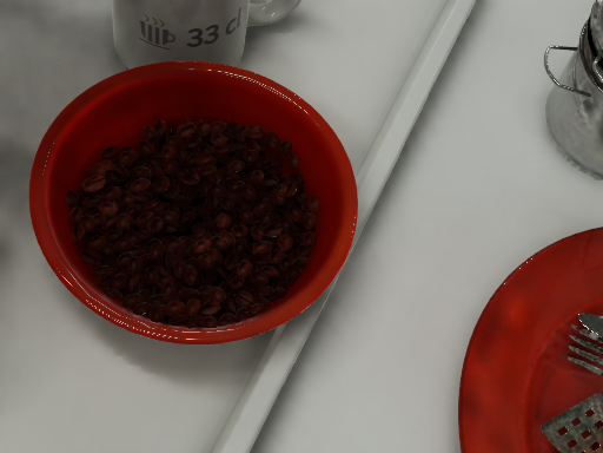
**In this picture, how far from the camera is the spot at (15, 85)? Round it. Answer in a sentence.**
The estimated depth of the spot at (15, 85) from the camera is 52 centimetres.

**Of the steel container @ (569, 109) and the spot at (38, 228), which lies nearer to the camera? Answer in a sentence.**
In this photo, of the steel container @ (569, 109) and the spot at (38, 228), the one closer to the camera is the spot at (38, 228).

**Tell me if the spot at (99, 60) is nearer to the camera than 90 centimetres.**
yes

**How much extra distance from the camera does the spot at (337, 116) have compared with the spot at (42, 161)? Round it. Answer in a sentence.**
Along the optical axis, the spot at (337, 116) is offset behind the spot at (42, 161) by 11 centimetres.

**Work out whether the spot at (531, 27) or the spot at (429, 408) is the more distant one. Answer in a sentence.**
Comparing how far the spot at (531, 27) and the spot at (429, 408) are from the camera, the farther is the spot at (531, 27).

